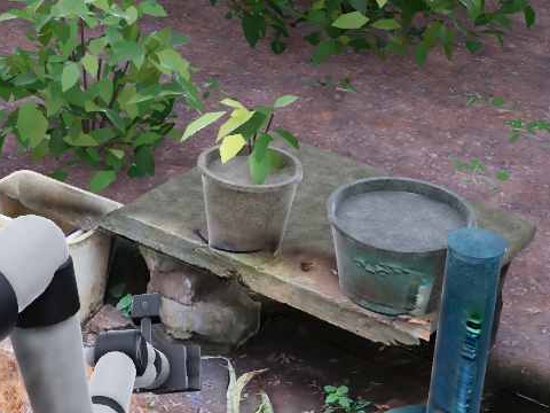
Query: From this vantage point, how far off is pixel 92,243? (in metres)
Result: Pixel 92,243 lies at roughly 3.02 meters from the camera.
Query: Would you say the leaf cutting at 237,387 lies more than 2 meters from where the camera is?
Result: yes
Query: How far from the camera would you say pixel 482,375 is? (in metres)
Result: Pixel 482,375 is at a depth of 2.68 meters.
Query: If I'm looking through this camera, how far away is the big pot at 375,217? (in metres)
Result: From where the picture was taken, the big pot at 375,217 is about 2.73 meters away.
